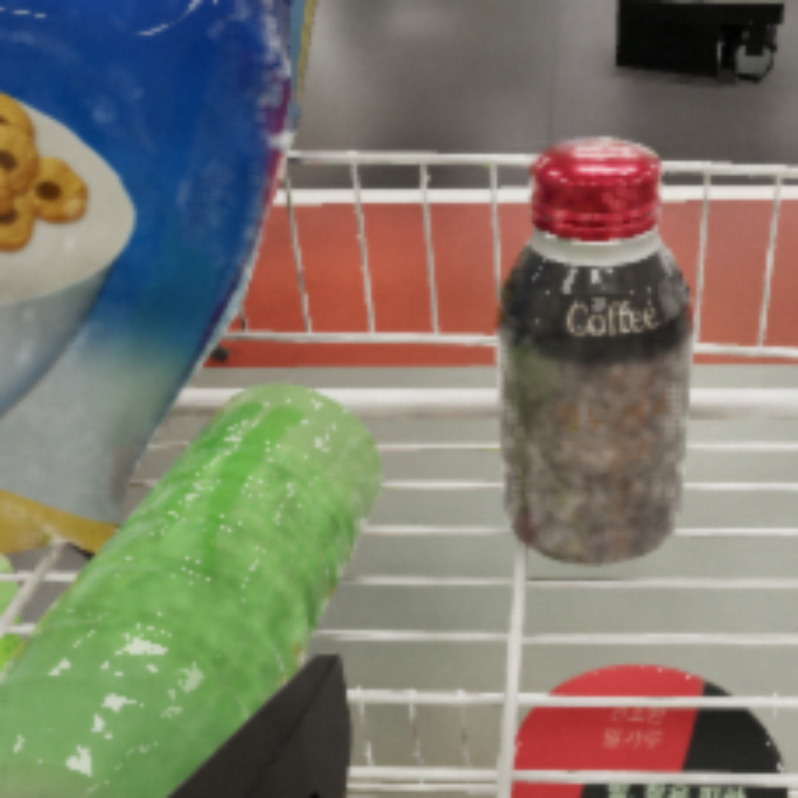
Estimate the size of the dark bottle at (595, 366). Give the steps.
True size ≈ 13.3 cm
Endpoints: (595, 137), (595, 566)
Size in the image = 566 - 137 = 429 px
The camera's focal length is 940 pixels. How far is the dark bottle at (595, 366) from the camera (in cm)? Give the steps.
Depth = focal length * true size / size in the image = 940 * 13.3 / 429 = 29.1 cm
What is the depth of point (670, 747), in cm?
40.6
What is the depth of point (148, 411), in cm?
29.8
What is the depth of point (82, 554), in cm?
124.2
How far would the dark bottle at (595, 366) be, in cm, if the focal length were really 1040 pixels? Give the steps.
Depth = focal length * true size / size in the image = 1040 * 13.3 / 429 = 32.2 cm
